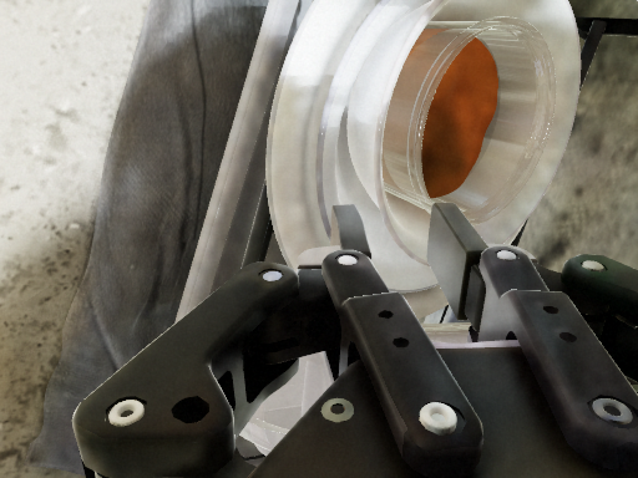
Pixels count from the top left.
<question>Left of the end effector or right of it, where's point (23, 42)?</question>
<answer>left</answer>
<question>Wrist camera view: which way, up or down, to aim the gripper at point (126, 37)?</question>
<answer>up</answer>
<question>What vertical jog, in the gripper's own frame, puts the fingertips in line with point (23, 42), in mm? Just the number. Positive means down.</question>
<answer>-50</answer>
<question>In this picture, point (274, 181) is left of the gripper or right?</question>
<answer>left</answer>
<question>Tell me if point (126, 37) is further right than the fingers. (yes/no)</question>
<answer>no</answer>
